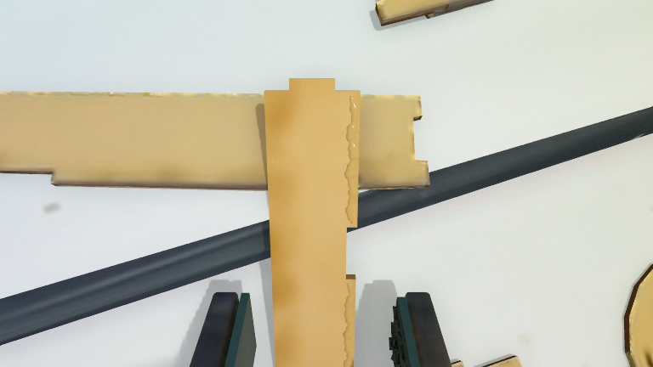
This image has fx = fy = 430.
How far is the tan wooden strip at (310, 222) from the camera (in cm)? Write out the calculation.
Actual size ≈ 2.1 cm
Endpoints: (269, 222), (356, 222)
Size in pixels = 356 − 269 = 87 px
Distance = focal length × actual size ÷ size in pixels = 430 × 2.1 ÷ 87 = 10.4 cm
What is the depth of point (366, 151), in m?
0.10
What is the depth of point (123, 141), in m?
0.10
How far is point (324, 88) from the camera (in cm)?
9.2
